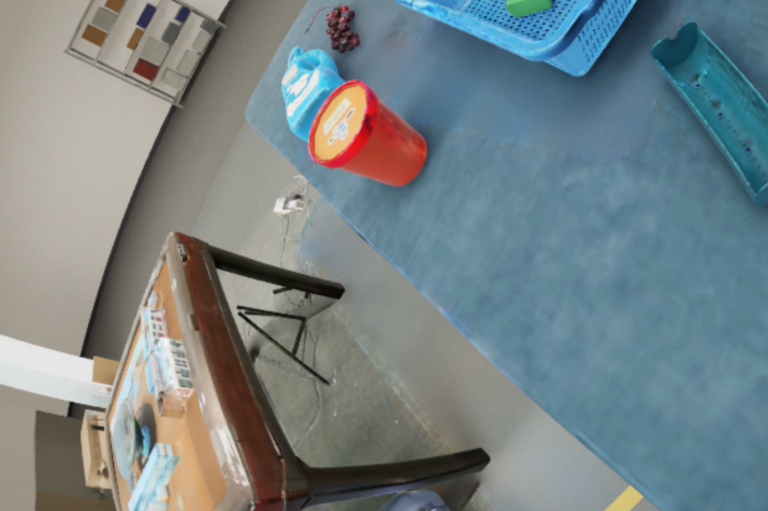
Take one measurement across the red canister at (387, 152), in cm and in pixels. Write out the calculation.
Physical size ≈ 8.5 cm
Opposite edges: (373, 179), (405, 122)
Apparent size = sqrt((405 - 373)^2 + (179 - 122)^2) = 65 px
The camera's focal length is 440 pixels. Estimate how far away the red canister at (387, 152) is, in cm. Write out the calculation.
Distance = focal length * physical size / apparent size = 440 * 8.5 / 65 = 57.5 cm
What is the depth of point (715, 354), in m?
0.270
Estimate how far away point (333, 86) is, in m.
0.732
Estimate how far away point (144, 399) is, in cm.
108.7
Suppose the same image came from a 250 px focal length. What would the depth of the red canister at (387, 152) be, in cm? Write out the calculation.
Distance = focal length * physical size / apparent size = 250 * 8.5 / 65 = 32.7 cm
